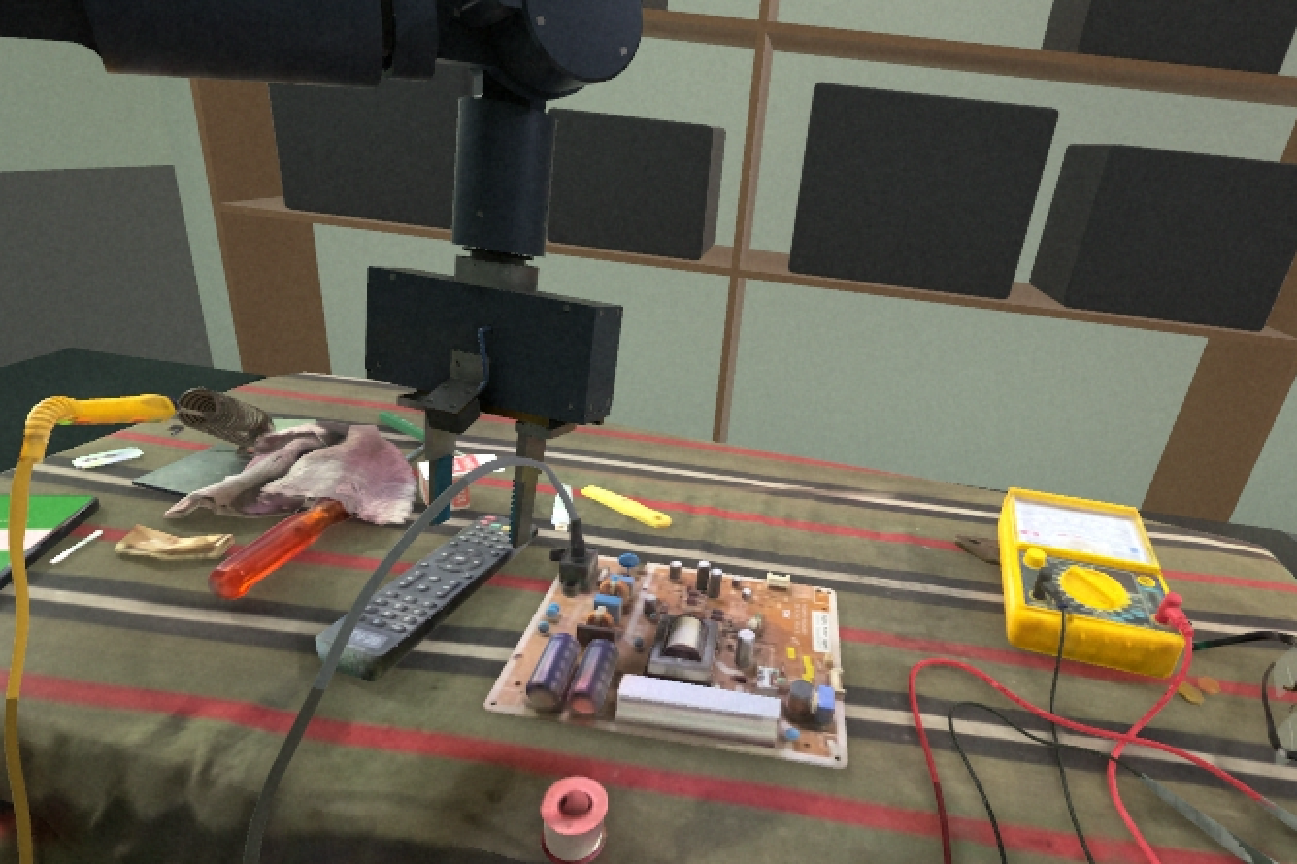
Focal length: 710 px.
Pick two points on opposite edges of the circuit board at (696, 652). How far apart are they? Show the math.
Physical span ~ 19.4 cm
Edges: (529, 625), (842, 676)
Span in pixels = sqrt((842 - 529)**2 + (676 - 625)**2) = 317 px
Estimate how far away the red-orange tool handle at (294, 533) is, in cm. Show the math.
Physical span ~ 10.5 cm
Edges: (211, 593), (341, 501)
Span in pixels = sqrt((341 - 211)**2 + (593 - 501)**2) = 159 px
Distance from the camera = focal length * physical span / span in pixels = 710 * 10.5 / 159 = 46.9 cm
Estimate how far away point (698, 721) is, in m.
0.38
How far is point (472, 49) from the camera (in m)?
0.37
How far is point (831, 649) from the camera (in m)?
0.46
